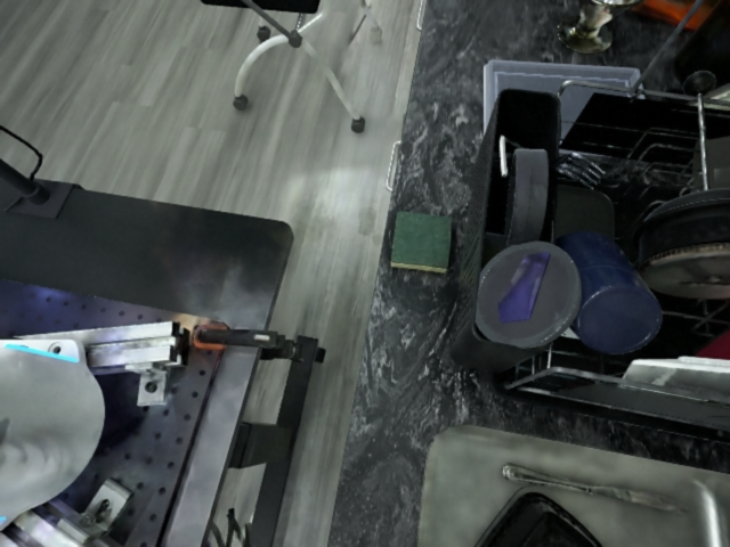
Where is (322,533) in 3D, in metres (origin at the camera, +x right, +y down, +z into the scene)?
(-0.122, 0.743, 1.144)

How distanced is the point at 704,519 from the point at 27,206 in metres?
1.01

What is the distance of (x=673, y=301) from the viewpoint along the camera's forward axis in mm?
464

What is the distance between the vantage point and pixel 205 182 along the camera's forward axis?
5.248ft

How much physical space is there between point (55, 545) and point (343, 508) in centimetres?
27.1

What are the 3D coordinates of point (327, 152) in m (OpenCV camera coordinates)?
(-0.152, -0.497, 1.642)

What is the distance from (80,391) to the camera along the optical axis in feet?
1.31

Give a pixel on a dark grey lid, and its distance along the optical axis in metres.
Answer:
[533, 213], 0.310 metres

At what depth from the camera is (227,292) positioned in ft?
1.73

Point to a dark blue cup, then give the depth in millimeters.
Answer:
(631, 308), 292 millimeters

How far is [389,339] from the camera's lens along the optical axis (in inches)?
18.46

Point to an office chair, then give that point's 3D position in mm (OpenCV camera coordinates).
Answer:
(272, 5), at (-296, -854, 1277)

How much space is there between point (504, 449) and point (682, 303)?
11.22 inches

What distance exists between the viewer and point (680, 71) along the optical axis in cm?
59.6

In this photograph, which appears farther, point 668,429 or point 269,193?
point 269,193

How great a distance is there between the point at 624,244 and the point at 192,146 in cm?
164.3

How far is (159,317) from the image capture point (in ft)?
1.66

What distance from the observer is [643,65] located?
24.35 inches

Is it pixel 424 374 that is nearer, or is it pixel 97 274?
pixel 424 374

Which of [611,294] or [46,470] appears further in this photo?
[46,470]
